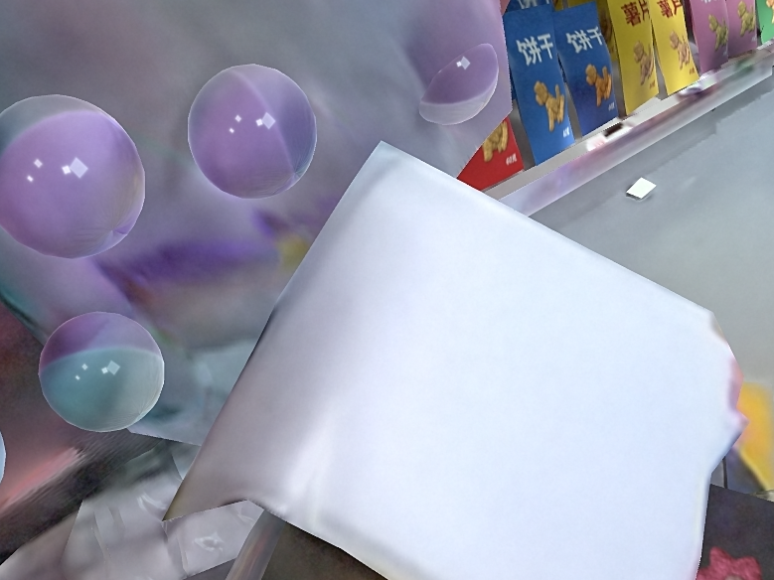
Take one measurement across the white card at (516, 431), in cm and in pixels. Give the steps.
Actual size ~ 20.4 cm
Edge pixels: (264, 327), (706, 511)
Apparent size = sqrt((706 - 264)**2 + (511 - 327)**2) = 479 px
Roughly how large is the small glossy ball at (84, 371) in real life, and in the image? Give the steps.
Actual size ~ 6.0 cm
Edge pixels: (38, 371), (163, 371)
Apparent size = 163 - 38 = 125 px
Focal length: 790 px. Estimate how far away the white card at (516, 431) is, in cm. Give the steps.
Distance from the camera = focal length * actual size / apparent size = 790 * 20.4 / 479 = 33.6 cm
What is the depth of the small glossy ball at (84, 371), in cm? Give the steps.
Distance from the camera = focal length * actual size / apparent size = 790 * 6.0 / 125 = 37.9 cm
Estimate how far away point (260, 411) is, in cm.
32.4
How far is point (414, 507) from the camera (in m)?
0.281
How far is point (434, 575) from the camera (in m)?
0.266
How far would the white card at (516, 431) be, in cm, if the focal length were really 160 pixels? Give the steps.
Distance from the camera = focal length * actual size / apparent size = 160 * 20.4 / 479 = 6.8 cm
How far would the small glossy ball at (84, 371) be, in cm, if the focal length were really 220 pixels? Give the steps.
Distance from the camera = focal length * actual size / apparent size = 220 * 6.0 / 125 = 10.6 cm
